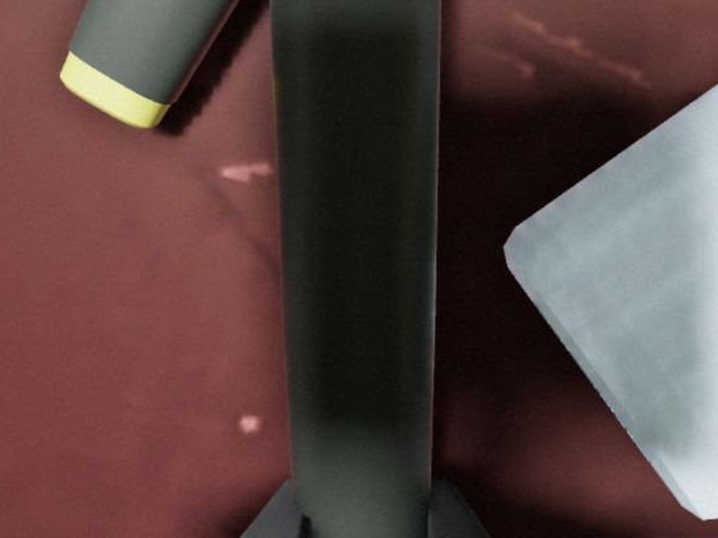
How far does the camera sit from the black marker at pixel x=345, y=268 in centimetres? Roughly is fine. 8 cm
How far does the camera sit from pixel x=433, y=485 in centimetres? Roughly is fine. 11 cm
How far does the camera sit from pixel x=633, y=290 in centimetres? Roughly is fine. 8 cm
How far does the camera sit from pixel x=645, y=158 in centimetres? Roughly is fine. 9 cm
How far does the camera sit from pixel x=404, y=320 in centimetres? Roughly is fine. 9 cm
